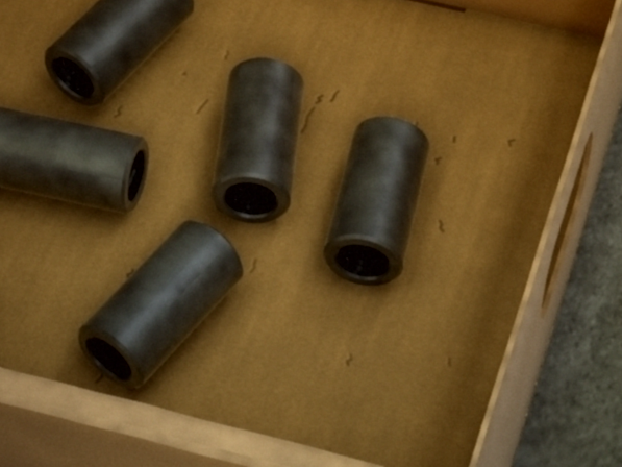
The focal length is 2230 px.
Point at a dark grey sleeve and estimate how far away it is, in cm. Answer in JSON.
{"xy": [125, 340], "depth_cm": 46.7}
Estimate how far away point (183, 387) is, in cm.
48.0
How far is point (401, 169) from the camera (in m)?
0.498
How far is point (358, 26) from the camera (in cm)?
54.8
